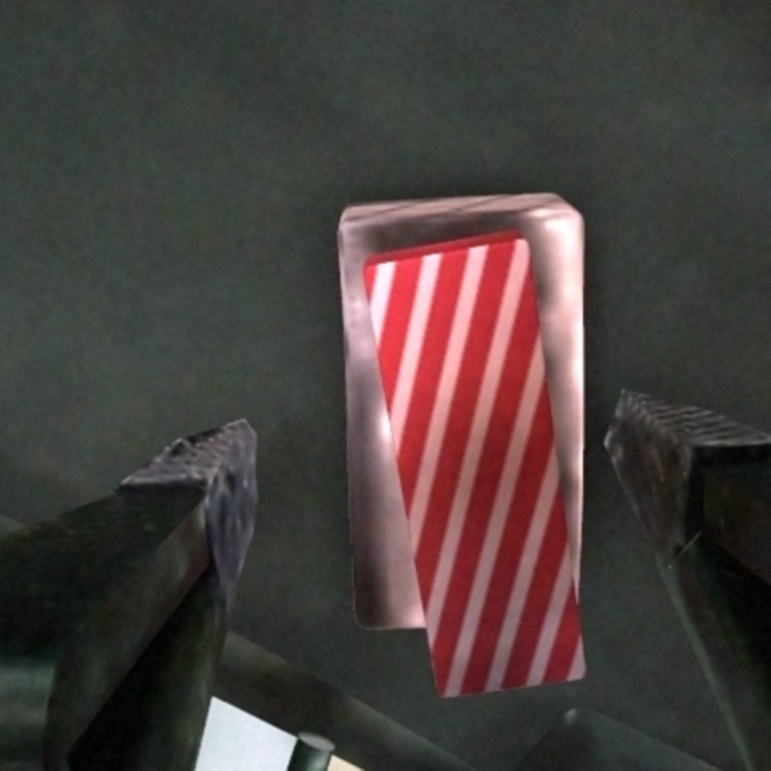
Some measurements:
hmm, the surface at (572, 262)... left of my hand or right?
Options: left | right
right
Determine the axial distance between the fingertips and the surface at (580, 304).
7 mm
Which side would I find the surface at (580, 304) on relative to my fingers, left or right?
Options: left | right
right
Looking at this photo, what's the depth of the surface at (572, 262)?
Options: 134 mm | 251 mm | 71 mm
134 mm
